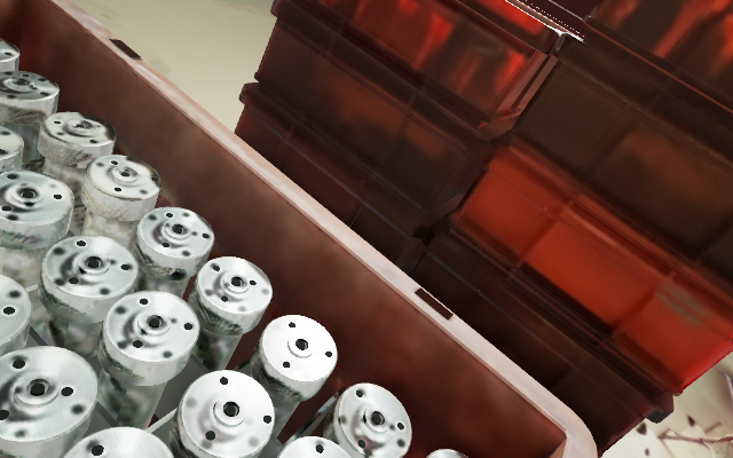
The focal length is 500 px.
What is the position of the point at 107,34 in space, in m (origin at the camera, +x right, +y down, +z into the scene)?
(-0.160, -0.119, 0.310)

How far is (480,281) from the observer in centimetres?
57.1

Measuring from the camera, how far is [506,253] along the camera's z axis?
1.850 feet

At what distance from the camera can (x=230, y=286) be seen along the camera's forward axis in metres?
0.234

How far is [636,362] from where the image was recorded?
0.524 m

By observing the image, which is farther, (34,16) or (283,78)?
(283,78)

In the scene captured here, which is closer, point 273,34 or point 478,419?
point 478,419

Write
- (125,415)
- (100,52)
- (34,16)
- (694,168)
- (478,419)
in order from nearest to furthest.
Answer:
(125,415) < (478,419) < (100,52) < (34,16) < (694,168)

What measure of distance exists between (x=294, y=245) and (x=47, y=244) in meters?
0.112

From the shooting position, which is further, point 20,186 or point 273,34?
point 273,34

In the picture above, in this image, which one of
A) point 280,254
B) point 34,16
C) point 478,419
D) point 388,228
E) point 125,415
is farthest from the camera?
point 388,228

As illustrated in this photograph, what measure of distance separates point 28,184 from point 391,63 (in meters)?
0.430

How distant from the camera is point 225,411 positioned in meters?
0.187

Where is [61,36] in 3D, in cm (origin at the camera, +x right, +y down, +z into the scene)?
(-19.0, -12.0, 31.4)

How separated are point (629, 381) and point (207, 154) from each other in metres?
0.481

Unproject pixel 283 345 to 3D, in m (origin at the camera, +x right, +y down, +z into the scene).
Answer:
(-0.037, 0.052, 0.224)

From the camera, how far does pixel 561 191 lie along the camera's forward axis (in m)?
0.506

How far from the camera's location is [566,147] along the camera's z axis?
1.655 feet

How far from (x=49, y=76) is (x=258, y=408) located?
0.887ft

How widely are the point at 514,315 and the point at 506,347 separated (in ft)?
0.172

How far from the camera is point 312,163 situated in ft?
2.164

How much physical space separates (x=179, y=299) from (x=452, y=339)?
123mm

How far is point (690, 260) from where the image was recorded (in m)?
0.482
